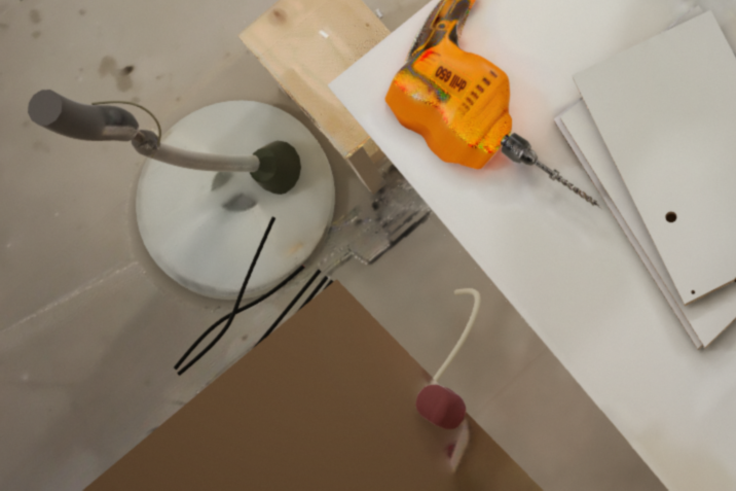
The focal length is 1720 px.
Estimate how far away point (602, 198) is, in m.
2.578
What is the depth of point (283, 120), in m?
3.511
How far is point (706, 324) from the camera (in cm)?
249.4
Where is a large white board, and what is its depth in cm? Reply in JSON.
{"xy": [724, 225], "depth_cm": 251.0}
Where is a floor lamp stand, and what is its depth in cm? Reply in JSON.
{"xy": [259, 171], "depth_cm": 340.1}
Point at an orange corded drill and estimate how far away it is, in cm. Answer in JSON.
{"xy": [430, 95], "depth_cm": 260.5}
